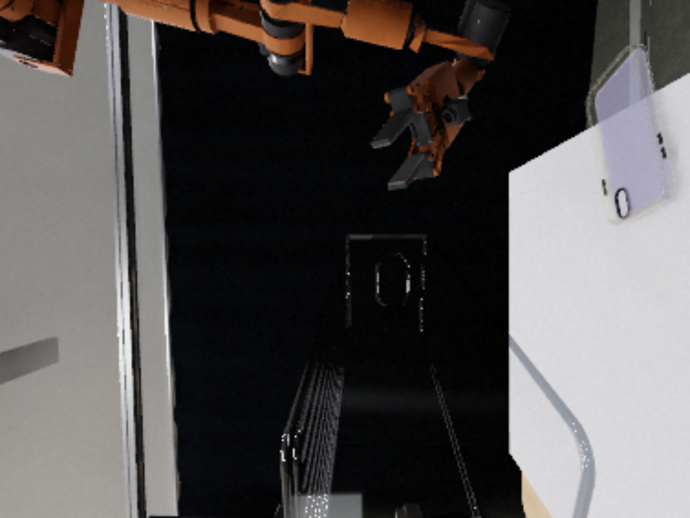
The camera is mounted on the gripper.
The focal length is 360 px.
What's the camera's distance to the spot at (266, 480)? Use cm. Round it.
163
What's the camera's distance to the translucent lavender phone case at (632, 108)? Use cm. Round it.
31
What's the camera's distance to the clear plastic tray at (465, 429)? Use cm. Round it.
9
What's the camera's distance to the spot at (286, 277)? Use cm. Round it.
161
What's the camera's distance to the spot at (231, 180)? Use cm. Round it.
159
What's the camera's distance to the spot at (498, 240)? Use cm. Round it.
160
